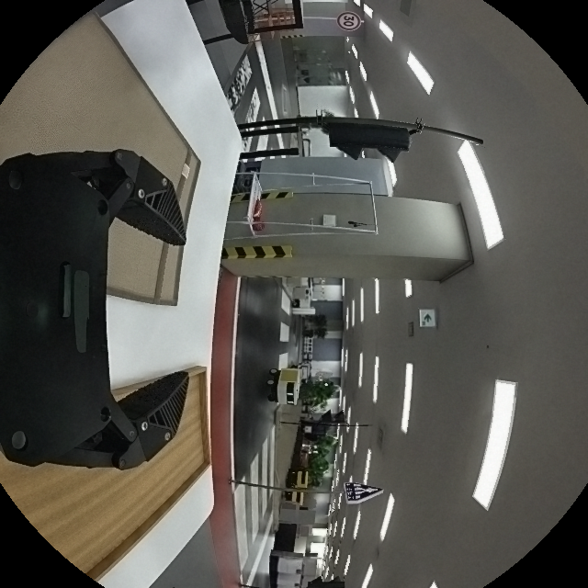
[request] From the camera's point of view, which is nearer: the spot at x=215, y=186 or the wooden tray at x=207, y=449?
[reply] the wooden tray at x=207, y=449
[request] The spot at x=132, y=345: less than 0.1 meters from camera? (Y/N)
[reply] N
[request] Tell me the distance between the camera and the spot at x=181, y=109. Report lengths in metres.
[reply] about 0.350 meters
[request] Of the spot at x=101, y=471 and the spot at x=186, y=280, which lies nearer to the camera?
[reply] the spot at x=101, y=471
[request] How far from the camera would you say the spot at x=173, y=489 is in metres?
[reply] about 0.321 meters
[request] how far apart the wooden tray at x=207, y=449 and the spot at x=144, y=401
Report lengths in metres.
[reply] about 0.491 meters
